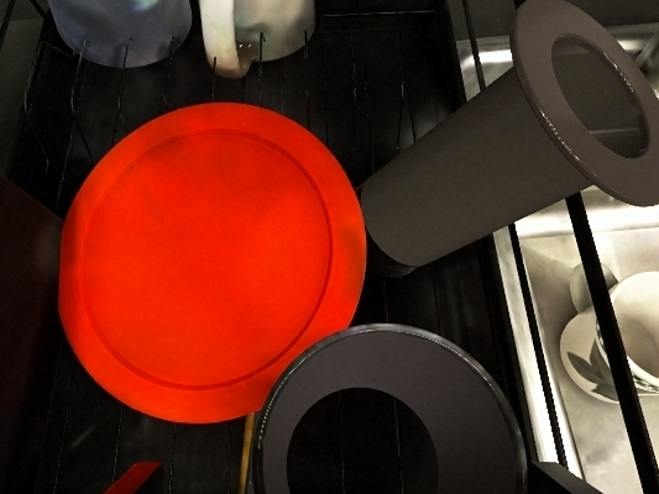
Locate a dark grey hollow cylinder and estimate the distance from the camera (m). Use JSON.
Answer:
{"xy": [469, 464], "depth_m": 0.169}

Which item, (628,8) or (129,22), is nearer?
(129,22)

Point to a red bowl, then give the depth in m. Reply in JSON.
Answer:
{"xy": [252, 284], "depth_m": 0.240}

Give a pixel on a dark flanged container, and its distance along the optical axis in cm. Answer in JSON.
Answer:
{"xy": [523, 156], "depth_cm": 17.9}

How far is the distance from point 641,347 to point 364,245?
0.313 meters

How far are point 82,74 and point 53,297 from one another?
0.199 m

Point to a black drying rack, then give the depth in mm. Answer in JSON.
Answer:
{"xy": [644, 445], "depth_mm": 170}

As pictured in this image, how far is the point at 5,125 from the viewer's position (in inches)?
14.80

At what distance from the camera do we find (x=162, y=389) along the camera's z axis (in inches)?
9.25

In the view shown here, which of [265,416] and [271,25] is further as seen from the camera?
[271,25]

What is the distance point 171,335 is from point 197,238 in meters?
0.048

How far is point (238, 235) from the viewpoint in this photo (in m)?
0.246

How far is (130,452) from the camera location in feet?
0.871

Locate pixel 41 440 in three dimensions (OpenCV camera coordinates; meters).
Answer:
(-0.132, 0.089, 0.232)

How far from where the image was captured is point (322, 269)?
0.771 feet

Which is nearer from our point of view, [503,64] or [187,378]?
[187,378]

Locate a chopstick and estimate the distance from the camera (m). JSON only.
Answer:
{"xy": [244, 476], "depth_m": 0.247}

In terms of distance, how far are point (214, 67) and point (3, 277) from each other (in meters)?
0.158

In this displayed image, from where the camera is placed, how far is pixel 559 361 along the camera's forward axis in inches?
16.83

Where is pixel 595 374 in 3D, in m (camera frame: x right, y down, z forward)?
(0.194, 0.093, 0.386)

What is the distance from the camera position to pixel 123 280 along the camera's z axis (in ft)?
0.829

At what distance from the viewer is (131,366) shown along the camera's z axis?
0.242m
